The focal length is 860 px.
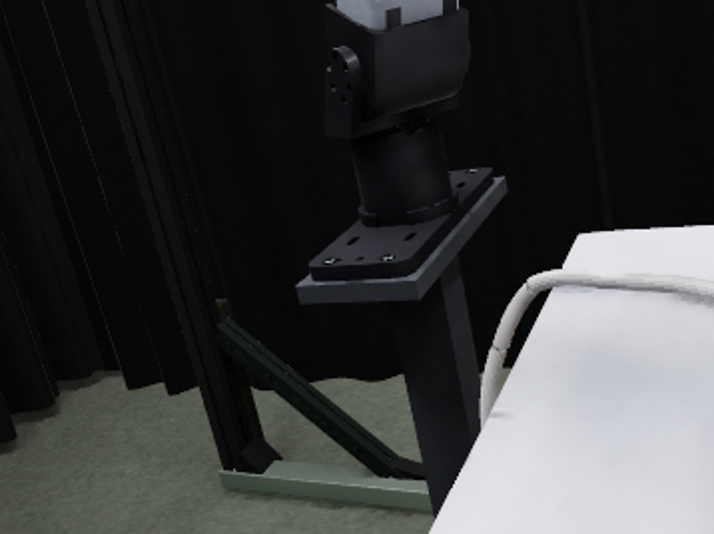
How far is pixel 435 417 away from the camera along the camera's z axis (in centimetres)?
62.6

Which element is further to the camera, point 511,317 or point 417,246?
point 417,246

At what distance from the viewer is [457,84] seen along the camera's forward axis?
1.780ft

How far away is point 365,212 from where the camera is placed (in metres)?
0.58

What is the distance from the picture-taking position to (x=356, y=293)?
1.678 feet

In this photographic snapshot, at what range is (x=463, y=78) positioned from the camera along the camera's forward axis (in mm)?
541

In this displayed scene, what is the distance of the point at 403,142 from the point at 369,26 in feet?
0.27

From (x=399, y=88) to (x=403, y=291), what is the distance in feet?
0.41

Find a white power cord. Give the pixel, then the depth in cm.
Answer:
[513,311], 44.5 cm

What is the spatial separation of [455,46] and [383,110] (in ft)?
0.19

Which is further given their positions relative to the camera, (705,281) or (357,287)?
(357,287)

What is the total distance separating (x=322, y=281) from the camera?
0.52 metres

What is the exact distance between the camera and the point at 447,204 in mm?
568

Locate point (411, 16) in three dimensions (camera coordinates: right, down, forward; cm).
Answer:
(3.2, -14.6, 50.0)

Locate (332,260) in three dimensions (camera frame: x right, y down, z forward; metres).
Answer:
(-0.015, -0.004, 0.522)

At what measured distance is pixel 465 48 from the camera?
0.53 meters

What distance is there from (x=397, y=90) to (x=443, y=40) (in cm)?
4.0

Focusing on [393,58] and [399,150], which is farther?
[399,150]
